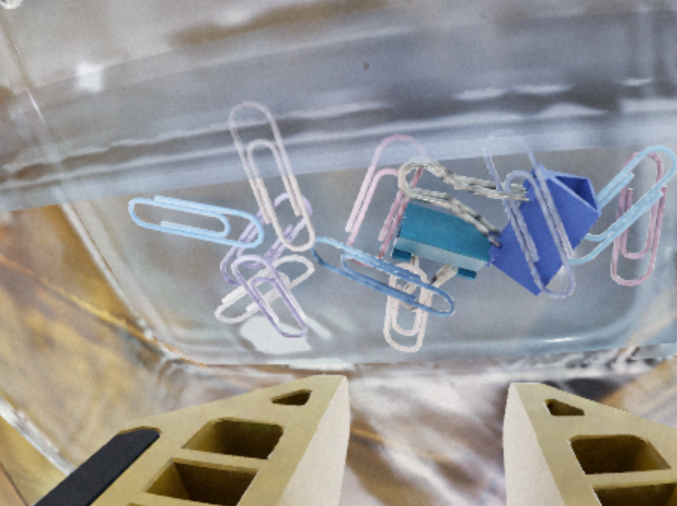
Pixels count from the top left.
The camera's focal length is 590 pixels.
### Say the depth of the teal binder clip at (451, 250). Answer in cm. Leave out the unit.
9.2

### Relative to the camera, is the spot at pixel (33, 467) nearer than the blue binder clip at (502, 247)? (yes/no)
no

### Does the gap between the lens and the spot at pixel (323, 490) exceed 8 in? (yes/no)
no

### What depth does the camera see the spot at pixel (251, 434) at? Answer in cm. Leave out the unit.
7.9

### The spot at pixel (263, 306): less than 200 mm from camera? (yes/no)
yes

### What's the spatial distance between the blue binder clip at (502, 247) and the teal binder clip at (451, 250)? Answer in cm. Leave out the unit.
0.8

